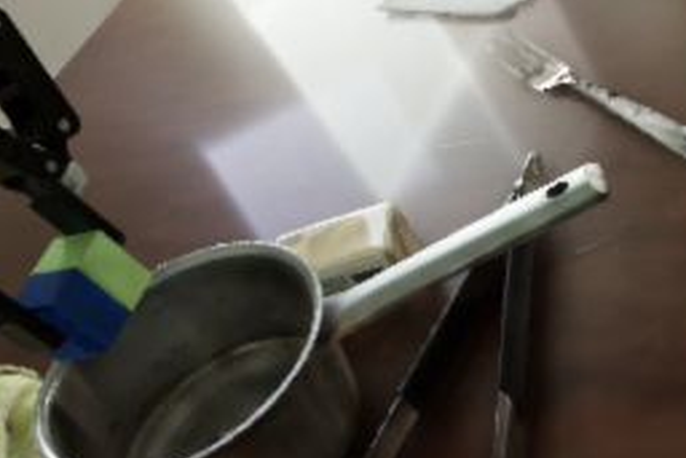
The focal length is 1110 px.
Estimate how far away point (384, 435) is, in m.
0.552
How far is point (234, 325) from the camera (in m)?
0.633
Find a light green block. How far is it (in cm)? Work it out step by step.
Pixel: (111, 271)
Opposite edges: (49, 246), (149, 283)
Span in pixels = sqrt((149 - 49)^2 + (283 - 246)^2) = 107 px
Actual span: about 4.4 cm
Depth = focal length * actual span / span in pixels = 1110 * 4.4 / 107 = 45.6 cm
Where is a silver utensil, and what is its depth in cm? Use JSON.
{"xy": [545, 79], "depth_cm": 73.5}
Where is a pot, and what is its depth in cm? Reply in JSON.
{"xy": [274, 378], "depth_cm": 62.6}
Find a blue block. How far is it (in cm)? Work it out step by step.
Pixel: (44, 293)
Opposite edges: (26, 281), (108, 350)
Span in pixels = sqrt((108 - 26)^2 + (350 - 281)^2) = 107 px
Actual span: about 4.5 cm
Depth = focal length * actual span / span in pixels = 1110 * 4.5 / 107 = 46.7 cm
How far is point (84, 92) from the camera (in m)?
1.058
